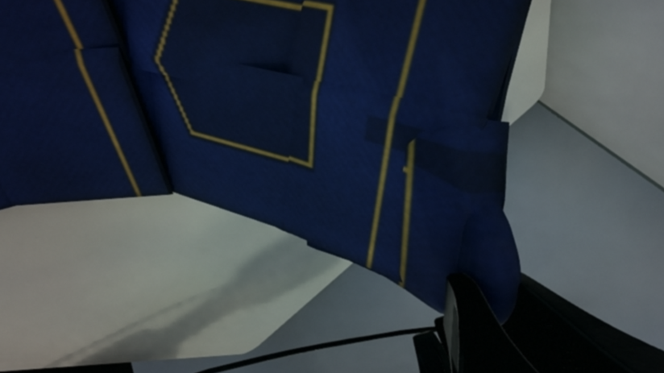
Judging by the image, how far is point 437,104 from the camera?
0.120 metres

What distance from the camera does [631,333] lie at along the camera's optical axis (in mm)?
432

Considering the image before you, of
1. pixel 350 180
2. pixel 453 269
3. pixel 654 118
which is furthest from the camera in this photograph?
pixel 654 118

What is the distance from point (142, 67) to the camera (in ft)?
0.547

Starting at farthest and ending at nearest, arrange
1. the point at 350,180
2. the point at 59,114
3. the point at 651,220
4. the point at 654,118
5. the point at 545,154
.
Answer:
the point at 545,154, the point at 651,220, the point at 654,118, the point at 59,114, the point at 350,180

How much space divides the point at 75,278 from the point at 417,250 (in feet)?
0.917

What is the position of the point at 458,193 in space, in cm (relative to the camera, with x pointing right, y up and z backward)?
(4.0, -0.2, -11.5)

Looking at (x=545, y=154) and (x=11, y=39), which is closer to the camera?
(x=11, y=39)

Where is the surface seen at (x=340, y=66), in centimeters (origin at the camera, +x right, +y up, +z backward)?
(0.3, 4.3, -13.4)

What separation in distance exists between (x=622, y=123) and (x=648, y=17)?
0.172 m

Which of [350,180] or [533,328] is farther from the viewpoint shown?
[350,180]

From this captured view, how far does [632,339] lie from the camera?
0.077 m

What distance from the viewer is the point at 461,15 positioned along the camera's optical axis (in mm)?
111

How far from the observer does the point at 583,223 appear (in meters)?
0.491

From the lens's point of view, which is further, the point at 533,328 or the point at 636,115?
the point at 636,115

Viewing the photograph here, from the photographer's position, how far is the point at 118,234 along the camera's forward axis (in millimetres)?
288

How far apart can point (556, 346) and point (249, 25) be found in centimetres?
14.5

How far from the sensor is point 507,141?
4.40 inches

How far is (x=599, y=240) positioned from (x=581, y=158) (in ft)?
0.393

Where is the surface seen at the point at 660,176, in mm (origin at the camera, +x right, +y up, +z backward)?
(419, 13, -451)

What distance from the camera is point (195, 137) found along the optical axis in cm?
17.8

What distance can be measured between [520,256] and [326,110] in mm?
476
